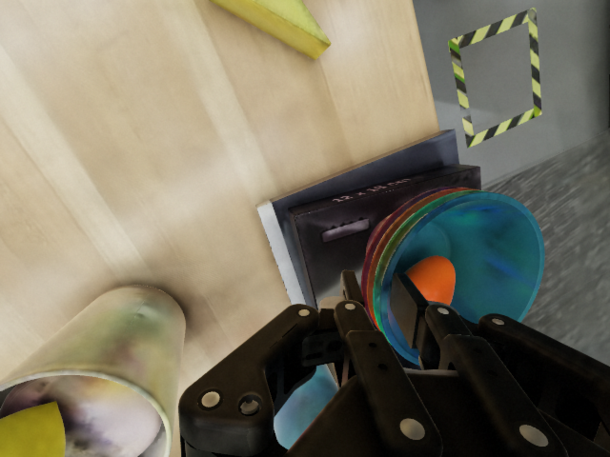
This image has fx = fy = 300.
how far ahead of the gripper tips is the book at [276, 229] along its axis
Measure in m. 0.100 m
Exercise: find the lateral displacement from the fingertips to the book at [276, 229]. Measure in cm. Left 6.5 cm
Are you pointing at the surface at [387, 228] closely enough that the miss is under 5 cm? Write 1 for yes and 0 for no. 1
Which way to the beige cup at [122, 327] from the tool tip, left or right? Left
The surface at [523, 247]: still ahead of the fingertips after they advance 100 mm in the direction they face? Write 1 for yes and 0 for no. 0
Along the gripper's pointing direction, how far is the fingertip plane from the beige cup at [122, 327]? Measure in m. 0.014 m
